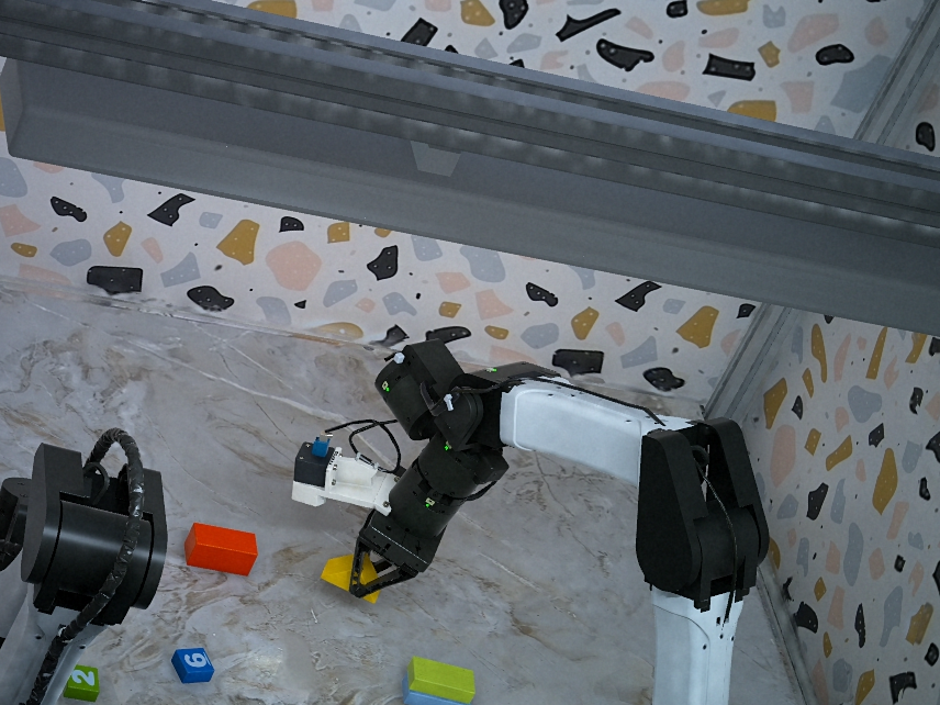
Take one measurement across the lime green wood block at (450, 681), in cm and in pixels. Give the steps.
Actual span ≈ 6.1 cm
Edges: (407, 671), (474, 688)
Span in the image = √((474 − 407)² + (688 − 671)²) = 69 px
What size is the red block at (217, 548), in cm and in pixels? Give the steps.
Actual span ≈ 6.7 cm
Edges: (184, 542), (258, 556)
Span in the image = √((258 − 184)² + (556 − 542)²) = 75 px
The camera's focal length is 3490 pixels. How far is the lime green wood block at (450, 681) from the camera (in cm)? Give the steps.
Distance = focal length × actual span / span in the image = 3490 × 6.1 / 69 = 308.5 cm
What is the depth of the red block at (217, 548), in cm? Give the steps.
Distance = focal length × actual span / span in the image = 3490 × 6.7 / 75 = 311.8 cm
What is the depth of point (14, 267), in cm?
335.4
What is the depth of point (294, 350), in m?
3.409
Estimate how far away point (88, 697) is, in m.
2.937
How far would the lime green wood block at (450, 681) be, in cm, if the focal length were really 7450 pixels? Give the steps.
Distance = focal length × actual span / span in the image = 7450 × 6.1 / 69 = 658.6 cm
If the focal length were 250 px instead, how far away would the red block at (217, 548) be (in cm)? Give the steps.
Distance = focal length × actual span / span in the image = 250 × 6.7 / 75 = 22.3 cm
